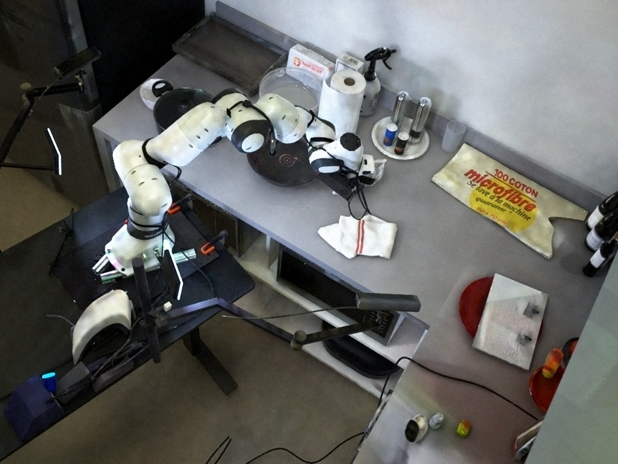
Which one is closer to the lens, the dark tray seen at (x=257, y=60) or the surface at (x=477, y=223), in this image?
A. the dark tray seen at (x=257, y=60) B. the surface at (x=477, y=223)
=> B.
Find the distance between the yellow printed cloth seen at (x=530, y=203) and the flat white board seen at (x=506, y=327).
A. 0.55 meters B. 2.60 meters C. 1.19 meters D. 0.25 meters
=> A.
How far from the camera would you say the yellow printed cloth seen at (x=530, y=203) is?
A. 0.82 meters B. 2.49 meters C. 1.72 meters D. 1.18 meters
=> B.
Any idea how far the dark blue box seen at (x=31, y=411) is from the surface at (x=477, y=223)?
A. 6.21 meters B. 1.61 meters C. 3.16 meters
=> B.
